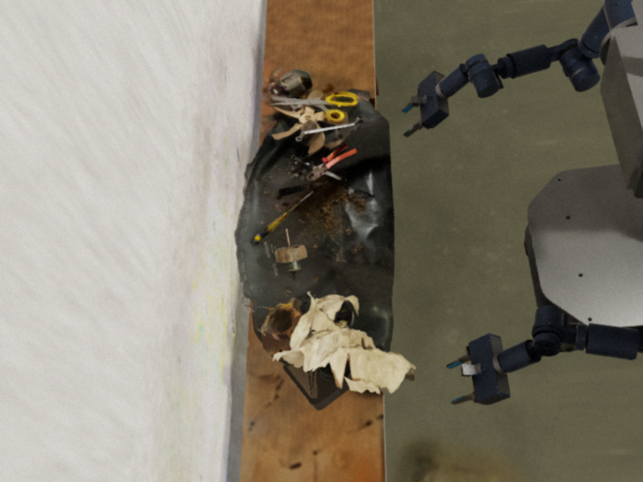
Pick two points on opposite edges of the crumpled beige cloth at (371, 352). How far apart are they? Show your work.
True size ≈ 33.2 cm
Edge pixels: (298, 322), (413, 369)
Size in the image = √((413 − 298)² + (369 − 322)²) = 124 px
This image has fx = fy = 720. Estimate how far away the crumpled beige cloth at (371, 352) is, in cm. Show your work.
Depth = focal length × true size / size in the image = 720 × 33.2 / 124 = 192.8 cm
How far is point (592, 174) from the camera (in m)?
2.249
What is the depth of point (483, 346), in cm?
182.3
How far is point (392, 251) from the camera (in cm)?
209.7
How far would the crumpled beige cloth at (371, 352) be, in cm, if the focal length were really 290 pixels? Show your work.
Depth = focal length × true size / size in the image = 290 × 33.2 / 124 = 77.6 cm
